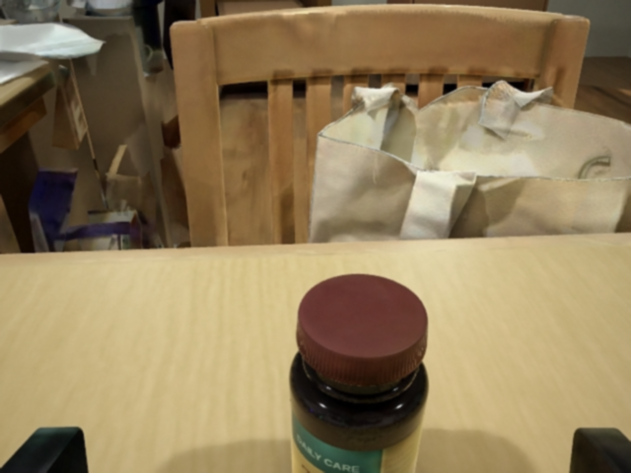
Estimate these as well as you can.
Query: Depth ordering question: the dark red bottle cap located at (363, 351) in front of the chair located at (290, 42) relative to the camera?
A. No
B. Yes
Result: B
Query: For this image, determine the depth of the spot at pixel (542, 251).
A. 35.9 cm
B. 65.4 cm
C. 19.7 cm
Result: A
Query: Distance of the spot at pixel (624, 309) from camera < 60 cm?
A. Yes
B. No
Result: A
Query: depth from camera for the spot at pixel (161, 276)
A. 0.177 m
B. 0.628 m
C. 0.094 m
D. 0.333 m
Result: D
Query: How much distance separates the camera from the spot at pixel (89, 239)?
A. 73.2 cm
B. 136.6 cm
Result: B
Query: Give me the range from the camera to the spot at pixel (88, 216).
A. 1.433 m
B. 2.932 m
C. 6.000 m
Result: A
